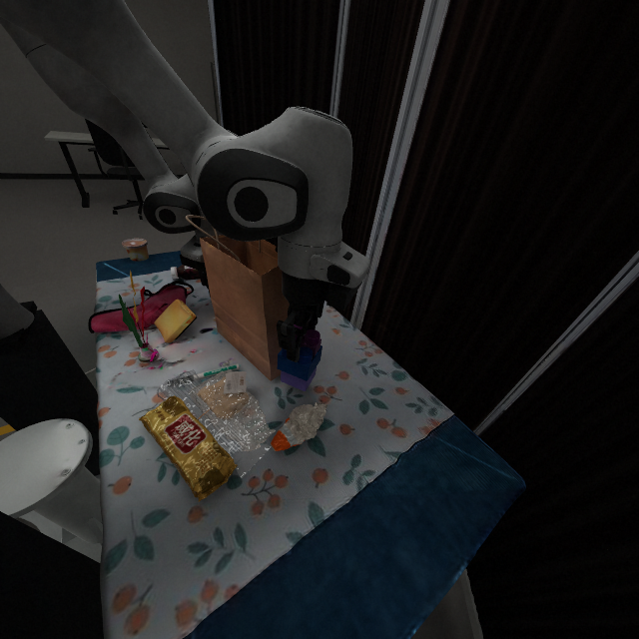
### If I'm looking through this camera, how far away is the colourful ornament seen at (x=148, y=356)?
Approximately 573 mm.

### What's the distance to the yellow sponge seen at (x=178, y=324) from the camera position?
Close to 618 mm.

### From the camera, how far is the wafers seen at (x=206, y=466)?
Depth: 383 mm.

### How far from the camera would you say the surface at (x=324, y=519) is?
I'd say 383 mm.

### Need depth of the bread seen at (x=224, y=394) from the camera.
Close to 473 mm.

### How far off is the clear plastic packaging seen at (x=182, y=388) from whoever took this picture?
It's roughly 495 mm from the lens.

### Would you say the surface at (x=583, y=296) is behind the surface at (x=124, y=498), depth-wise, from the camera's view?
Yes.

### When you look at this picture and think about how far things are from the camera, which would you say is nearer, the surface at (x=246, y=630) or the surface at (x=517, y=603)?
I'd say the surface at (x=246, y=630).

